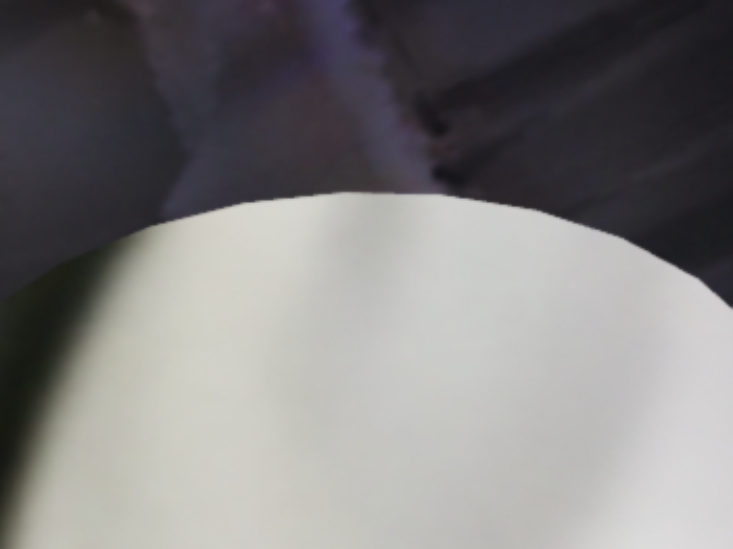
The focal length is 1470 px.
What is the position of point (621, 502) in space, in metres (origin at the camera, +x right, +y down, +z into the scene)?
(0.009, 0.008, 0.049)

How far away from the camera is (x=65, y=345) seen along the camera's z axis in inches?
2.16

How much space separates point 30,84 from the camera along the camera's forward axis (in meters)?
0.15

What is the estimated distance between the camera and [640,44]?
145mm

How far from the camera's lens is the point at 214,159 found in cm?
15.4

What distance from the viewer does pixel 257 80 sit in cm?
15.0

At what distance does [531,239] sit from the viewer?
0.200ft

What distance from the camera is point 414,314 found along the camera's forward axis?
0.06 meters

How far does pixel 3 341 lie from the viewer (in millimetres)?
55

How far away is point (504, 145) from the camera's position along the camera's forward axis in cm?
15.1

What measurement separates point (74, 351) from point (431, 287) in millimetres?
14

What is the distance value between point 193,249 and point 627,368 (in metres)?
0.02

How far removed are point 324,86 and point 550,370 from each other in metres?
0.10

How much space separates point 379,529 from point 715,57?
107 millimetres

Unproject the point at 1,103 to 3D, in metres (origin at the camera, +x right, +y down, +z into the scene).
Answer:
(-0.038, -0.018, 0.153)

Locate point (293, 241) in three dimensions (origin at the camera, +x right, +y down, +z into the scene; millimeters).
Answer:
(-3, -1, 60)
